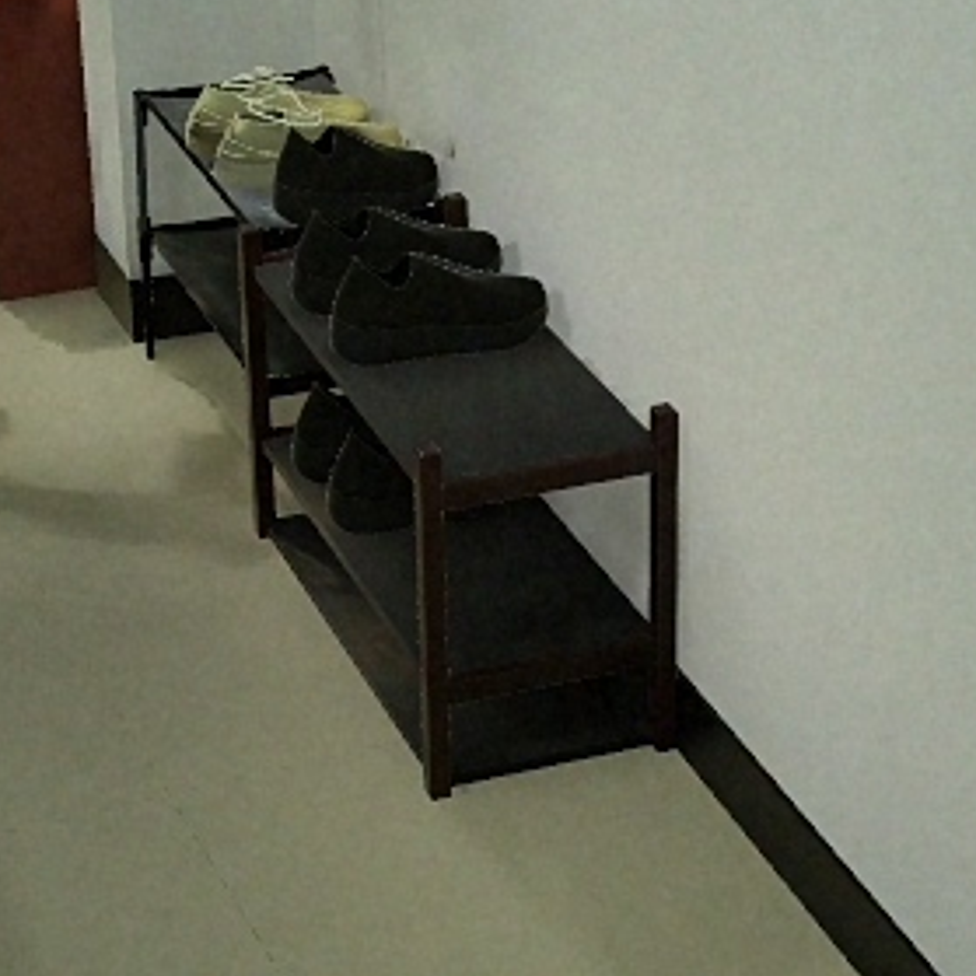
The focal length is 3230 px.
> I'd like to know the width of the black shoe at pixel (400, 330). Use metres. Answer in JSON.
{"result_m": 0.11}
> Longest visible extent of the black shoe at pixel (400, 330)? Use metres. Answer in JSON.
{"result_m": 0.25}
